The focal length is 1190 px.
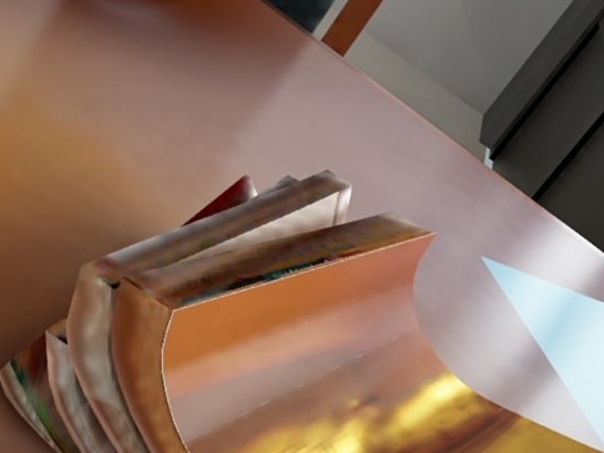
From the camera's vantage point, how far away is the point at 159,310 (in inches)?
8.09

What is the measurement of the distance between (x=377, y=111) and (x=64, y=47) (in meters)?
0.182

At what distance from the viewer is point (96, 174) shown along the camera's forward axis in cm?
33.5

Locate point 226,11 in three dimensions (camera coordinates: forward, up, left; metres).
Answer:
(0.521, 0.094, 0.033)

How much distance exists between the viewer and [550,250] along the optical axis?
1.707 ft

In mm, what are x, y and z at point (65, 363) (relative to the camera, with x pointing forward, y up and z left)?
(223, -26, 45)

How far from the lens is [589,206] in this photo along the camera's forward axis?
7.186 ft

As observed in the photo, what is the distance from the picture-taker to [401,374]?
0.285 meters

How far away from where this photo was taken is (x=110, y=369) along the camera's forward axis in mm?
219

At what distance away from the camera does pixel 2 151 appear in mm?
314

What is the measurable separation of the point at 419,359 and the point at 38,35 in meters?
0.174

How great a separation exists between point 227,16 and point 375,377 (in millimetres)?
277

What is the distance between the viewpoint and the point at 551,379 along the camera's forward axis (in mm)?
408

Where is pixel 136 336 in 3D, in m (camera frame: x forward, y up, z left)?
(0.211, -0.019, 0.029)

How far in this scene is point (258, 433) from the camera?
0.761ft
